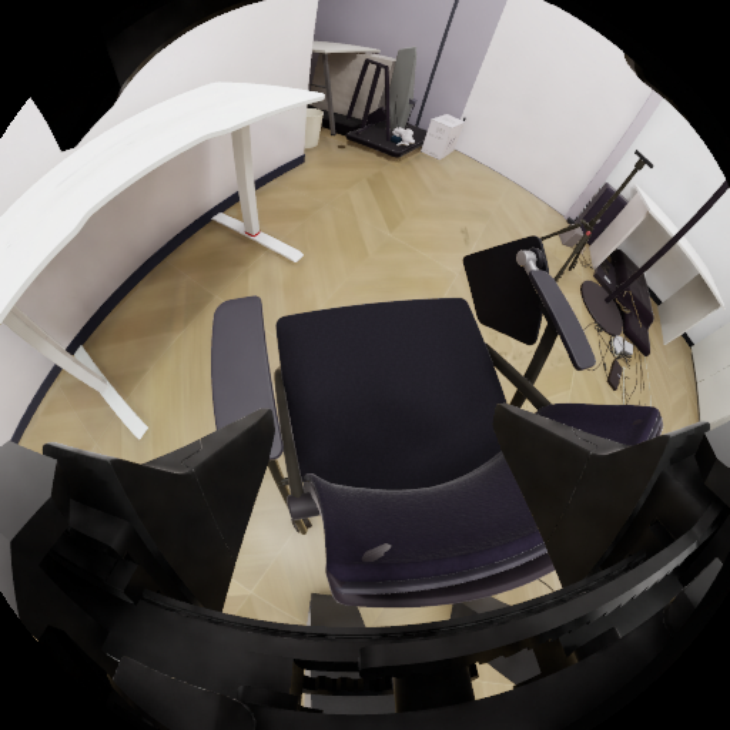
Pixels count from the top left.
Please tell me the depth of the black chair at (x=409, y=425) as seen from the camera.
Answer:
0.531 m
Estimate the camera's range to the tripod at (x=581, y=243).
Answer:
1.301 m
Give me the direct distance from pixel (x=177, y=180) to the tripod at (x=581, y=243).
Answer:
2.124 m
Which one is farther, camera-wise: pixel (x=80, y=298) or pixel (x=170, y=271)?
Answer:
pixel (x=170, y=271)
